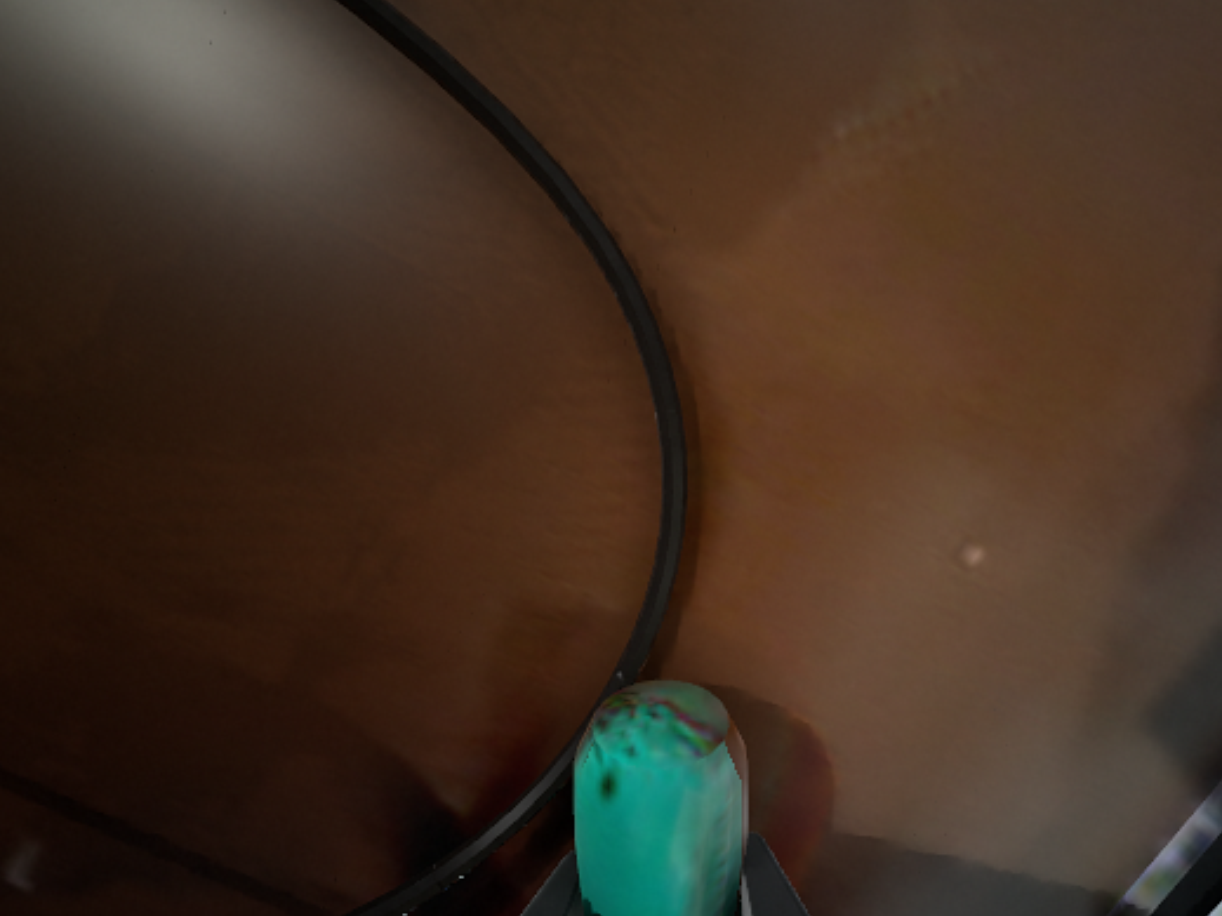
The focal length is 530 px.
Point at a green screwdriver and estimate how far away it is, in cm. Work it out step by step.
Position in the image: (632, 787)
Opposite edges: (574, 810), (746, 810)
Size in pixels = 746 − 574 = 172 px
Physical size ≈ 1.9 cm
Distance from the camera = focal length × physical size ÷ size in pixels = 530 × 1.9 ÷ 172 = 5.9 cm
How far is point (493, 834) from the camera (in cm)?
6.9
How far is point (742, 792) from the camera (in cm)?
6.1
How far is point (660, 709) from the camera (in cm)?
6.3
